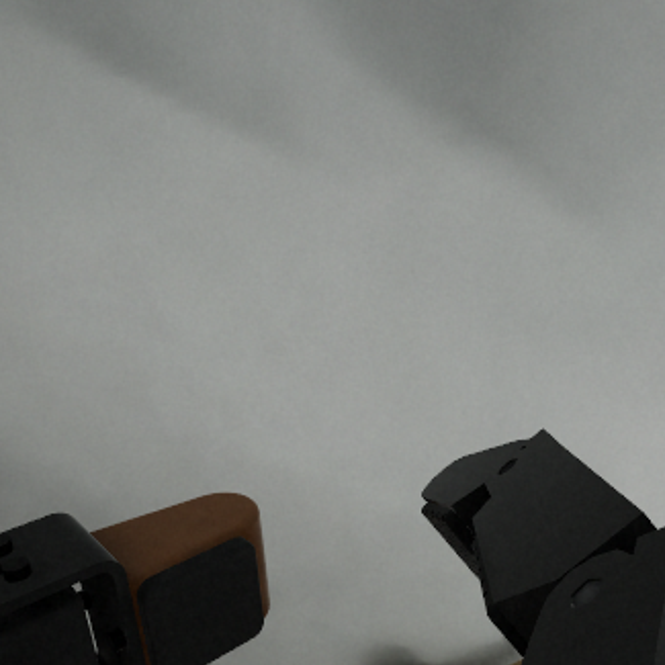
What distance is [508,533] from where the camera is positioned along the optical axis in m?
0.093

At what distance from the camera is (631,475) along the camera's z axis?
236 millimetres

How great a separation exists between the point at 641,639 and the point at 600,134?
157mm

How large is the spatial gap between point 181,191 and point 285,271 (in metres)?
0.033

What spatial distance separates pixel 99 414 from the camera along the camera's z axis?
24.9cm

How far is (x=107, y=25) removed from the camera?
190 millimetres

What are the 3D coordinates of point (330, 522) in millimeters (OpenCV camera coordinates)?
(0, 69, 262)

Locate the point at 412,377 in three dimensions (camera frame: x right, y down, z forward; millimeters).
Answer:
(25, 14, 228)

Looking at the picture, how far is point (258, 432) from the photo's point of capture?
245 millimetres

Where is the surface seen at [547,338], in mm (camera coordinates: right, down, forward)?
(64, 2, 215)

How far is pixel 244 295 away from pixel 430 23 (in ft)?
0.290

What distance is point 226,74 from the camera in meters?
0.192

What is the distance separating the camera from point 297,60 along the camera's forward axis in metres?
0.187

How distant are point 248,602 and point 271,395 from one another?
0.106m

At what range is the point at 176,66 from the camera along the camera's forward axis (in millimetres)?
192

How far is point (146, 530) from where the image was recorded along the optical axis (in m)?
0.136

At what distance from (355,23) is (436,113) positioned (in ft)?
0.090

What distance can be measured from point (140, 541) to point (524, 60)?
13.7cm
